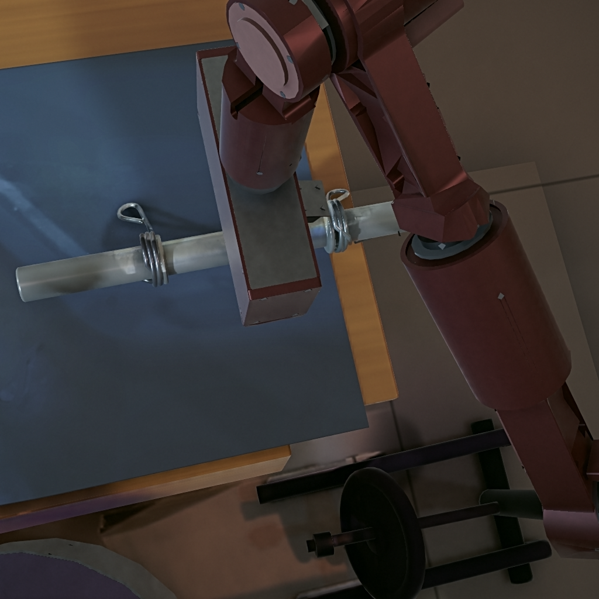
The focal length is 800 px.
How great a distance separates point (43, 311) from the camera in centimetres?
66.3

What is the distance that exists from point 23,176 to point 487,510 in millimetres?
909

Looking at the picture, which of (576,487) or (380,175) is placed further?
(380,175)

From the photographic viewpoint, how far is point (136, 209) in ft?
2.273

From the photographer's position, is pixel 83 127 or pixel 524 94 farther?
pixel 524 94

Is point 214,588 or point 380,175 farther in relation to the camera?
point 380,175

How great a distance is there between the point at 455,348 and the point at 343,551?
3.340 feet

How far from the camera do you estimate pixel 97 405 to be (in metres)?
0.651

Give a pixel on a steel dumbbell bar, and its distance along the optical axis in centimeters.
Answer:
(36, 283), 59.5 centimeters

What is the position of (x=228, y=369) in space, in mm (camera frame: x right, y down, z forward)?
(-60, 59, 671)

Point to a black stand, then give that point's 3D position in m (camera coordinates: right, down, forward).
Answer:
(378, 551), at (0.122, 0.392, 1.238)

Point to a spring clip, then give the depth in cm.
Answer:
(157, 277), 60.8 cm

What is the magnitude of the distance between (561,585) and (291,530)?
0.486m

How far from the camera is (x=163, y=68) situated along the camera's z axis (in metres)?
0.726

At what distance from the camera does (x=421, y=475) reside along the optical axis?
1.413 metres

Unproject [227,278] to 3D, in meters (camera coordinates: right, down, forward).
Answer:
(-0.062, -0.018, 0.688)

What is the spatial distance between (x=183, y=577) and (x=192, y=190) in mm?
843

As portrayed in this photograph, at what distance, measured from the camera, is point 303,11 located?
323 mm

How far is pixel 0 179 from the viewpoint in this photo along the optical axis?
0.684 meters

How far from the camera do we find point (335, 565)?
1361 mm
